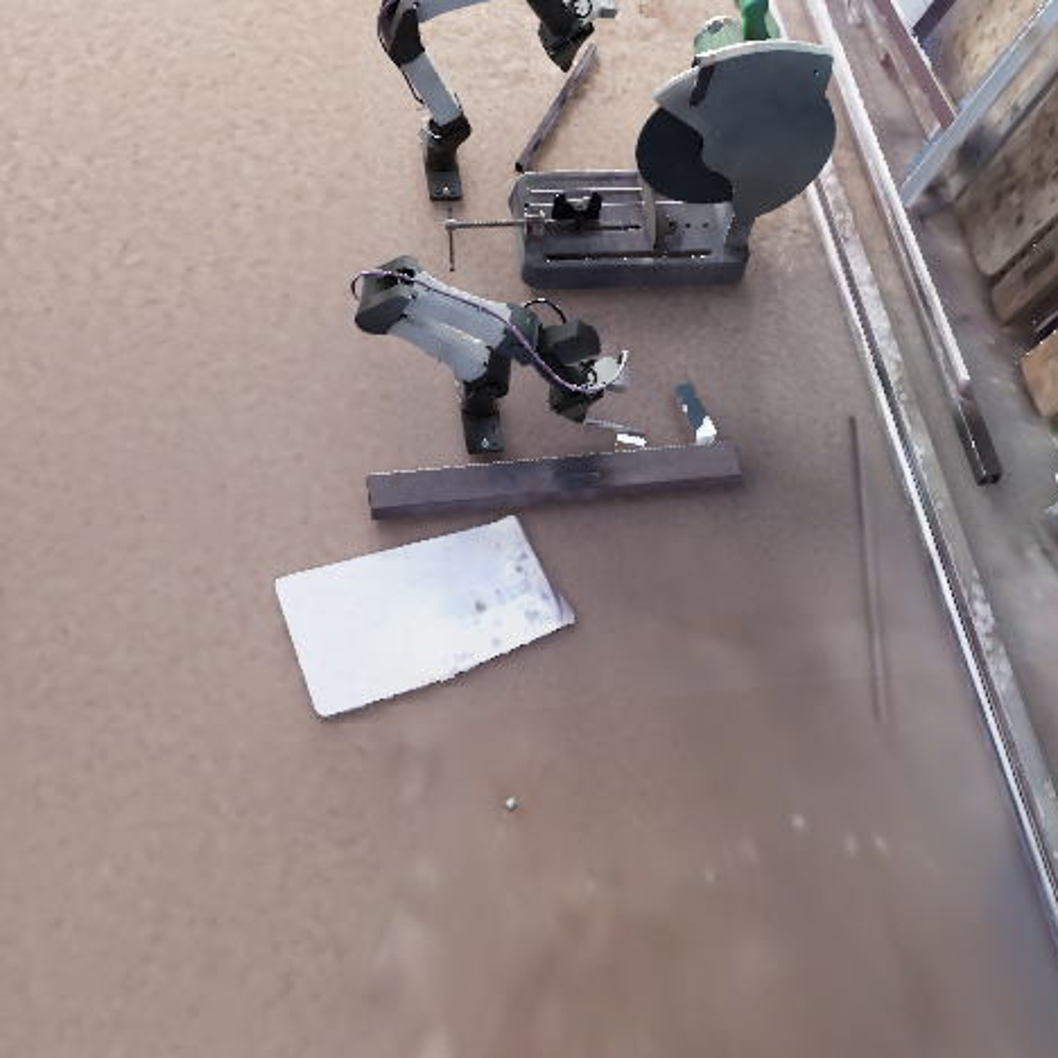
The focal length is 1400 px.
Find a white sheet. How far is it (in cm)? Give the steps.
Location: (412, 631)
Edges: (296, 650), (542, 572)
Span in pixels = sqrt((542 - 296)**2 + (650 - 572)**2) = 258 px
Actual span ~ 44.9 cm
Distance = focal length * actual span / span in pixels = 1400 * 44.9 / 258 = 243.6 cm
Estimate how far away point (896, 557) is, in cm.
251.3
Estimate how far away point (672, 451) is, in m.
2.551
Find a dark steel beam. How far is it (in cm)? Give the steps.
Location: (564, 482)
Edges: (368, 497), (736, 463)
Span in pixels = sqrt((736 - 368)**2 + (497 - 463)**2) = 370 px
Actual span ~ 67.2 cm
Distance = focal length * actual span / span in pixels = 1400 * 67.2 / 370 = 254.3 cm
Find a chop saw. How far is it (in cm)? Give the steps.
Location: (717, 134)
Edges: (533, 287), (831, 72)
Span in pixels = sqrt((831 - 533)**2 + (287 - 72)**2) = 367 px
Actual span ~ 68.8 cm
Distance = focal length * actual span / span in pixels = 1400 * 68.8 / 367 = 262.5 cm
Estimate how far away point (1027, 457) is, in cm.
263.8
